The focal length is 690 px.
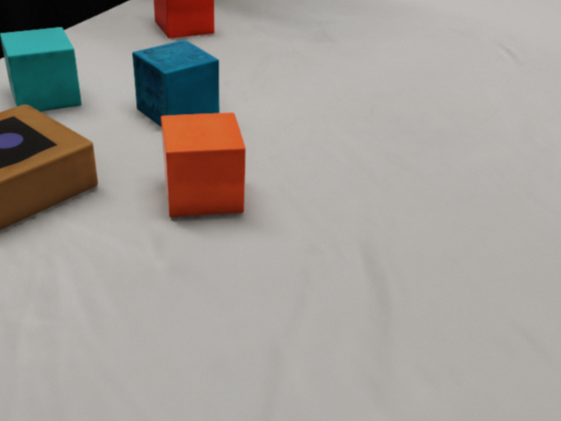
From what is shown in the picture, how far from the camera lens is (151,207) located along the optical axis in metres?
0.503

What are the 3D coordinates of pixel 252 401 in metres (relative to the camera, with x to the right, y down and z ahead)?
(-0.015, 0.101, 0.363)

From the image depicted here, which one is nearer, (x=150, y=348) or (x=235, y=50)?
(x=150, y=348)

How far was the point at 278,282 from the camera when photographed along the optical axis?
442 mm

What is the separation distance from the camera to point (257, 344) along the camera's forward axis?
1.302ft

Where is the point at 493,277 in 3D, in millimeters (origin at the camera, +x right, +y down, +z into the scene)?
(141, 45, 456)

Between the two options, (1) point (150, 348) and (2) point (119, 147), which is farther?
(2) point (119, 147)

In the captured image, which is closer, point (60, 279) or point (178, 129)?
point (60, 279)

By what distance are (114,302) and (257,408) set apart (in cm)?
11.8

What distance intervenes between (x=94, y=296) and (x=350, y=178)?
22.5 centimetres

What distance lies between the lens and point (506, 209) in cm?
52.2

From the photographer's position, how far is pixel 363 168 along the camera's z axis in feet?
1.839

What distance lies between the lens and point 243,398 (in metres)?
0.364

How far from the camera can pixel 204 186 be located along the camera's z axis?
480 millimetres

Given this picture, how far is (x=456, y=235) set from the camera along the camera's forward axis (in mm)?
492

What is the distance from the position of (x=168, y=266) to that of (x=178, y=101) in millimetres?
185

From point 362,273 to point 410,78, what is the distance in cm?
32.3

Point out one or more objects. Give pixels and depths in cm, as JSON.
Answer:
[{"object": "orange cube", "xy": [194, 152], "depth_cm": 46.4}, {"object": "wooden block", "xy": [18, 145], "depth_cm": 49.0}, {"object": "teal cube", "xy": [48, 67], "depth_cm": 59.4}, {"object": "blue cube", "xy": [169, 89], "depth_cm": 57.0}]
